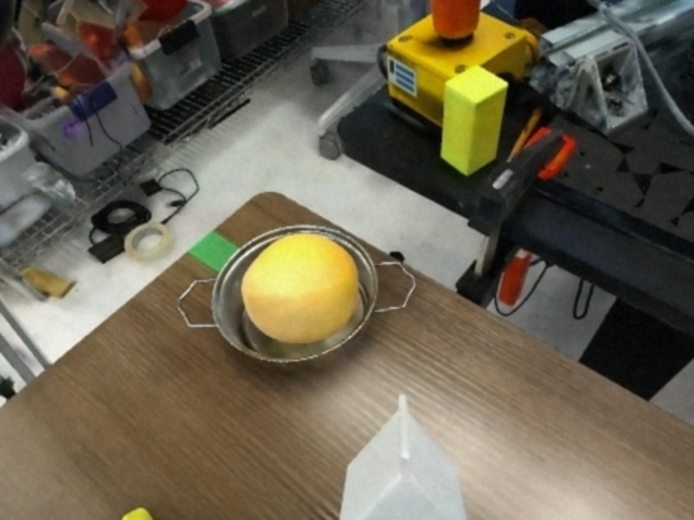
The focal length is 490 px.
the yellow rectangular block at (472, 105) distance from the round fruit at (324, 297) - 16 cm
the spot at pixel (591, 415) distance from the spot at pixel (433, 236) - 102 cm
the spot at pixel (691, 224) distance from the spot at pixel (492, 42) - 18 cm
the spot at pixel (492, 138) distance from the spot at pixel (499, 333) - 14 cm
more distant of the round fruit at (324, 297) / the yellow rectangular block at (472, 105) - the yellow rectangular block
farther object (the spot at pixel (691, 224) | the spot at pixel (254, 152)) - the spot at pixel (254, 152)
